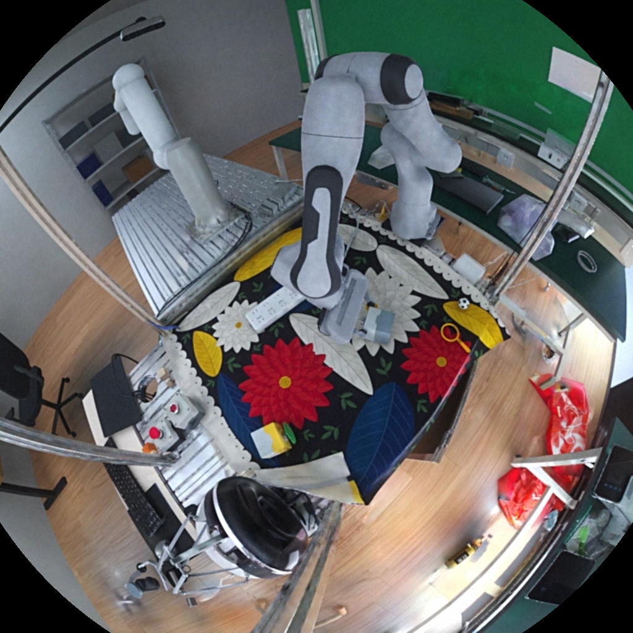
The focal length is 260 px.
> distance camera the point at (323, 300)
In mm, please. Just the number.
612
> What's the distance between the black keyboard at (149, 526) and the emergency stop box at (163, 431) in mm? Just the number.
336
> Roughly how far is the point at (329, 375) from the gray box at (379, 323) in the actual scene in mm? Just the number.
193
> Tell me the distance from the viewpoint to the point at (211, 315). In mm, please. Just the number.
845
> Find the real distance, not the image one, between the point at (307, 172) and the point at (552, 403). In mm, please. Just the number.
1788
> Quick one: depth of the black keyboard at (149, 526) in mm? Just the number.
487
